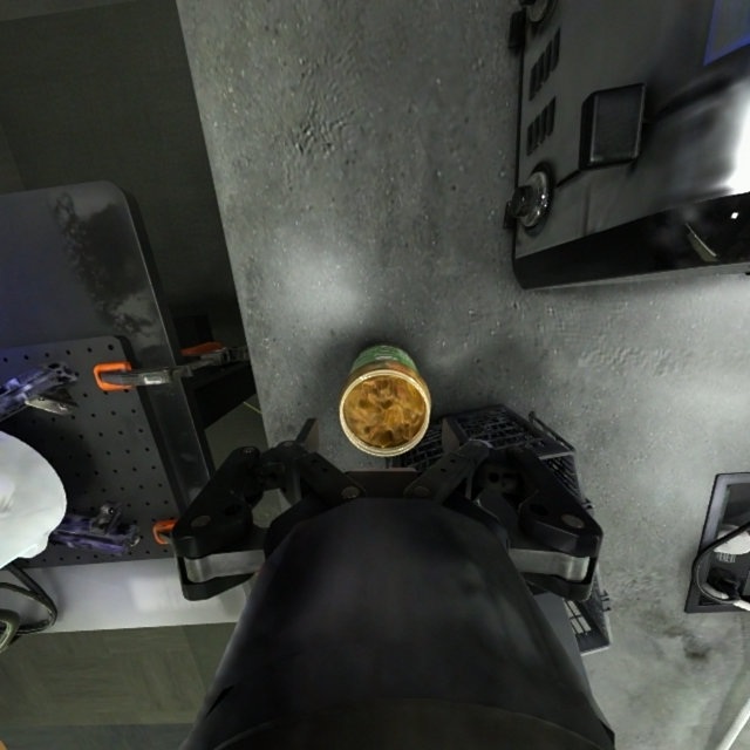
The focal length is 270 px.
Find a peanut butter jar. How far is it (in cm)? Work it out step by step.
Location: (388, 386)
Edge pixels: (344, 381), (428, 421)
Apparent span = sqrt((428 - 344)^2 + (421 - 381)^2) = 93 px
True span ≈ 7.2 cm
Distance = focal length * true span / apparent span = 270 * 7.2 / 93 = 20.9 cm
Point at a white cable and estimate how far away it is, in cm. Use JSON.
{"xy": [728, 738], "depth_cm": 44.5}
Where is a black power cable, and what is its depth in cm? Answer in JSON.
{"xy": [724, 577], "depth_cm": 38.5}
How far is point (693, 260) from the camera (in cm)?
13.1
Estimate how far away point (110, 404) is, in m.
0.322
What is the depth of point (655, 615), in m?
0.400
